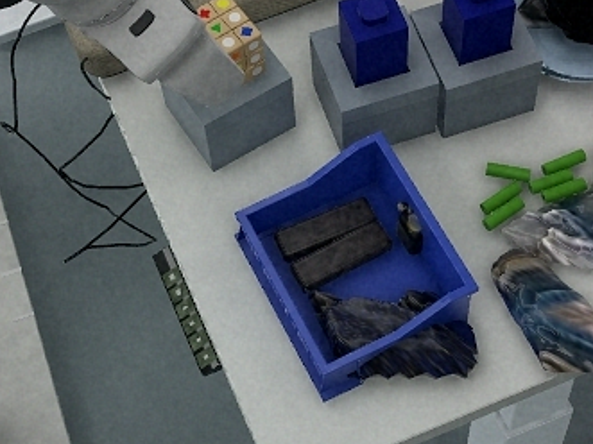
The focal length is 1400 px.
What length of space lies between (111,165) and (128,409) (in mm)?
405

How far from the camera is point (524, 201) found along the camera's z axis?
4.143ft

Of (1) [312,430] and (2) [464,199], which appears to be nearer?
(1) [312,430]

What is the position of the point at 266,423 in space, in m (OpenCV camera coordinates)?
(-0.026, 0.169, 1.172)

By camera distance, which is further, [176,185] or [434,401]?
[176,185]

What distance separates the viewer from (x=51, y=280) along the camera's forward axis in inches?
81.17

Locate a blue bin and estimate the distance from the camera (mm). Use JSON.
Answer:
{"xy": [341, 298], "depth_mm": 1222}

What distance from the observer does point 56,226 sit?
2106 millimetres

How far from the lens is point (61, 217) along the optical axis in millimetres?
2113

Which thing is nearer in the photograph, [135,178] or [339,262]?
[339,262]

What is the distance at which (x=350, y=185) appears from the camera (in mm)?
1260

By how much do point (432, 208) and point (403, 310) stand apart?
0.129 metres

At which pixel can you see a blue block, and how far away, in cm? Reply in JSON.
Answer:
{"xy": [364, 20], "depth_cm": 118.4}

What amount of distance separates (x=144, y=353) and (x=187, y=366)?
0.066 m

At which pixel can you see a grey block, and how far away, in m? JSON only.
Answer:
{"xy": [464, 99], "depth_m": 1.252}

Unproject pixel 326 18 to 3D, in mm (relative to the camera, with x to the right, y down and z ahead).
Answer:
(30, -200, 1373)

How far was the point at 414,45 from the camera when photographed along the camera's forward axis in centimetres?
125.3

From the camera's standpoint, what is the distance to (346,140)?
1.265 metres

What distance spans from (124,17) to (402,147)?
0.362m

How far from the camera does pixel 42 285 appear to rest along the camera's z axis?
2.058 meters
